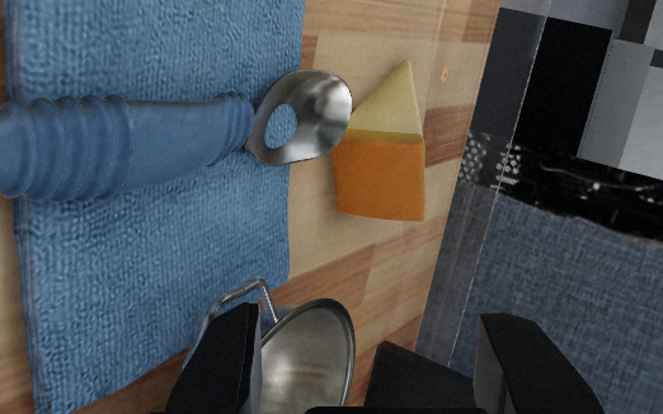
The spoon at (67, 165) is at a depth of 0.160 meters.
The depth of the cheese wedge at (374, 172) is 0.291 meters.
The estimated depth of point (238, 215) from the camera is 0.240 meters.
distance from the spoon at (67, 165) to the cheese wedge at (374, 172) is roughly 0.147 meters
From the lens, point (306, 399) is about 0.300 meters away.
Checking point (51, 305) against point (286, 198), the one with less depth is point (51, 305).
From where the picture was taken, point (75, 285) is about 0.187 meters away.
